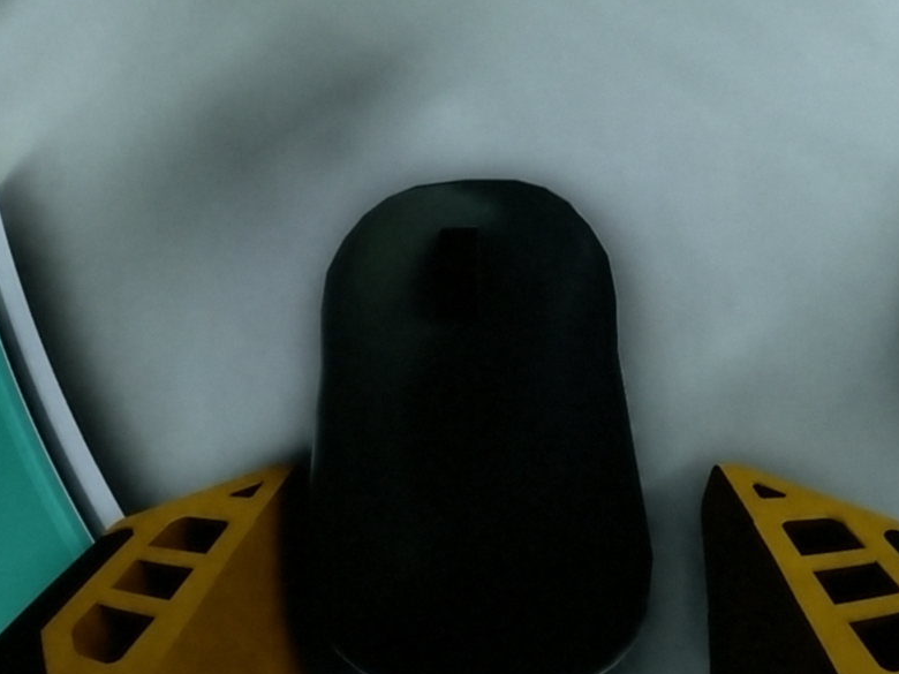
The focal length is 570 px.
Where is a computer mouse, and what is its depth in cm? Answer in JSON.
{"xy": [444, 472], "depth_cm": 7.7}
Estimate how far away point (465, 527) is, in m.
0.075
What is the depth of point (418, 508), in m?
0.076
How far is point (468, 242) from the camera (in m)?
0.084
